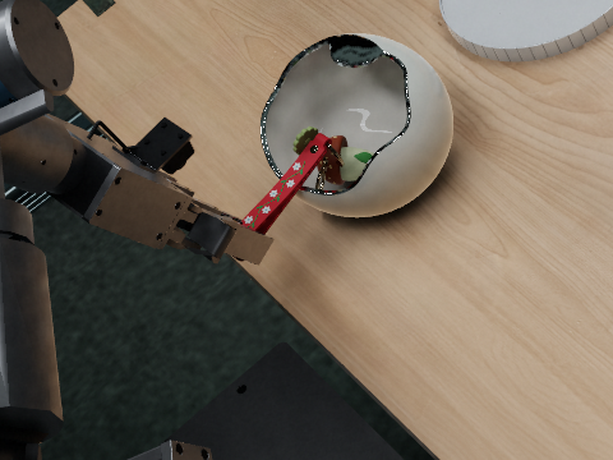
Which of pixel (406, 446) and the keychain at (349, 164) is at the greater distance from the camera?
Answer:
Pixel (406, 446) is further.
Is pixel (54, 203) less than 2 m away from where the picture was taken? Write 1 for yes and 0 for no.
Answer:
0
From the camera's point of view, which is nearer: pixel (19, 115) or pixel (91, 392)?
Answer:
The closer one is pixel (19, 115).
